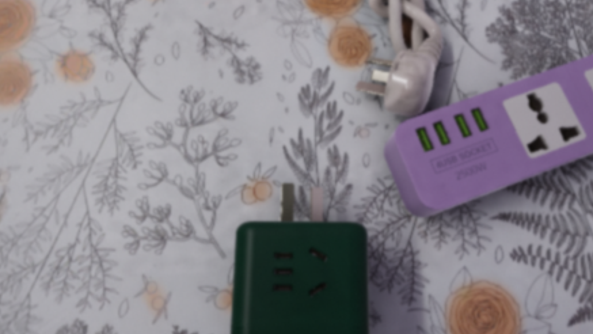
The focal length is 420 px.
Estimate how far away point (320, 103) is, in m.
0.252
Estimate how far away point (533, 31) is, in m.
0.268
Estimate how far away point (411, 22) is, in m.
0.267
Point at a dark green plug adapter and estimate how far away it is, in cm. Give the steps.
Location: (320, 291)
Opposite edges: (233, 274), (368, 274)
Span in the image = 368 - 233 = 135 px
Actual span ≈ 5.6 cm
Distance from the camera = focal length * actual span / span in the image = 420 * 5.6 / 135 = 17.4 cm
